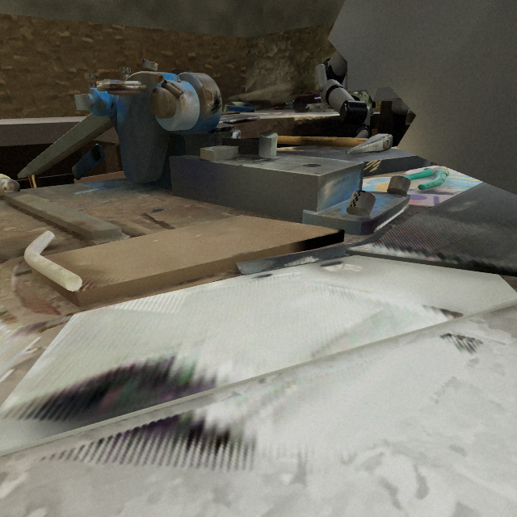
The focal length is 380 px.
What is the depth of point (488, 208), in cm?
33.6
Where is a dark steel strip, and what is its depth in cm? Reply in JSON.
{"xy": [303, 260], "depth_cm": 25.3}
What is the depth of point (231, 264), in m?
0.251
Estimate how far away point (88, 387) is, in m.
0.146
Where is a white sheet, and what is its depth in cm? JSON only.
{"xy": [386, 298], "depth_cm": 20.7}
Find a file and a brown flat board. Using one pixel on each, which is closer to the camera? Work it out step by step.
File: at (43, 204), depth ~ 36.2 cm
Brown flat board: at (155, 263), depth ~ 23.7 cm
Comparison: 23.7 < 36.2
Closer: brown flat board
